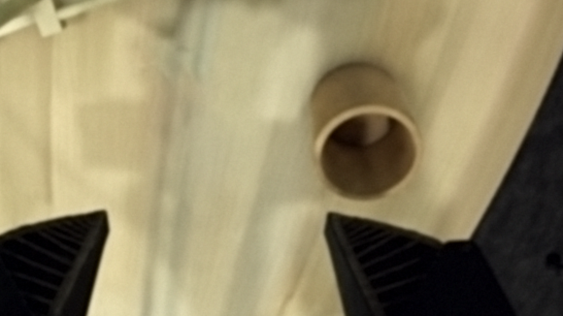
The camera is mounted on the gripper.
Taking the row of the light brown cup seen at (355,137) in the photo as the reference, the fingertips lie below it.
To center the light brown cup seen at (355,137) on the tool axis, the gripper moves 3.3 in right and 1.0 in down.
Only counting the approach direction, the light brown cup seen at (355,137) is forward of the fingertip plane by 4.1 in.
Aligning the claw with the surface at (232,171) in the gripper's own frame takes 0.4 in right and 2.4 in down.
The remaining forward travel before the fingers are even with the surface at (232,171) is 4.8 in.
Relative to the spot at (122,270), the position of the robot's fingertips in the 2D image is higher.
